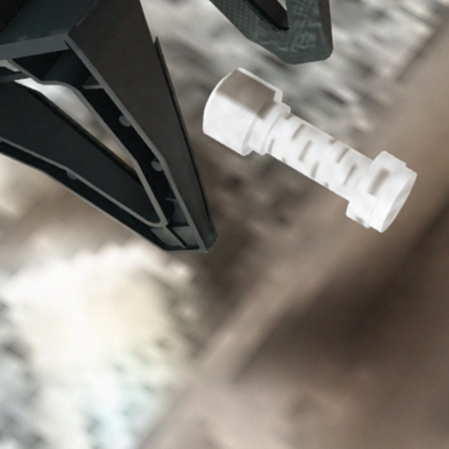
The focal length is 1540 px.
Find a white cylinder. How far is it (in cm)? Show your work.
Pixel: (379, 181)
Edges: (211, 93), (402, 205)
Apparent span = sqrt((402 - 211)^2 + (205 - 93)^2) = 221 px
Real span: about 5.5 cm
Distance from the camera = focal length * real span / apparent span = 1540 * 5.5 / 221 = 38.3 cm
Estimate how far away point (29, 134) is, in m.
0.328
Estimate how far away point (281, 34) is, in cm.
38.0
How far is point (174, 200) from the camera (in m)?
0.333
